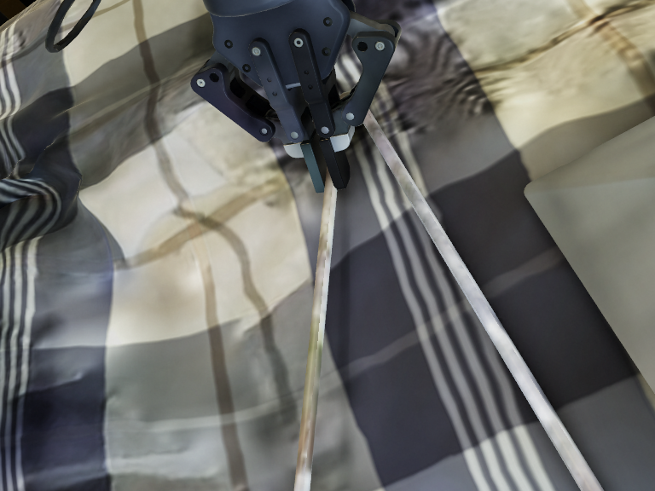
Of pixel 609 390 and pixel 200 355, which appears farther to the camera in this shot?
pixel 200 355

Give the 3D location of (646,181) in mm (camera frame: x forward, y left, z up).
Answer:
(334, -147, 29)

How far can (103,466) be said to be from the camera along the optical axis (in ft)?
1.437

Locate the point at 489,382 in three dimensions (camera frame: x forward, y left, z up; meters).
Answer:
(0.366, -0.082, -0.069)

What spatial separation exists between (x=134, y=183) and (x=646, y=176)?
1.160ft

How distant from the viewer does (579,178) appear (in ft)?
1.206

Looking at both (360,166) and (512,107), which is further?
(360,166)

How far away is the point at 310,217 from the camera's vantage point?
0.491m

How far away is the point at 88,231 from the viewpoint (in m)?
0.568

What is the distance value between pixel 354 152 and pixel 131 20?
308 mm

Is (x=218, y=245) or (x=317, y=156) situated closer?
(x=317, y=156)

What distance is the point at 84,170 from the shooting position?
1.890 feet

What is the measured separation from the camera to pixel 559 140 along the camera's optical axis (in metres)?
0.399

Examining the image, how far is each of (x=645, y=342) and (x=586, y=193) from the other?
0.083 meters

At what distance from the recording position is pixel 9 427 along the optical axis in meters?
0.484

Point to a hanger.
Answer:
[553, 425]

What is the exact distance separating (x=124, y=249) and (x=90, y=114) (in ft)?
0.431

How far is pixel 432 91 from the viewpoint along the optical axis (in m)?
0.477
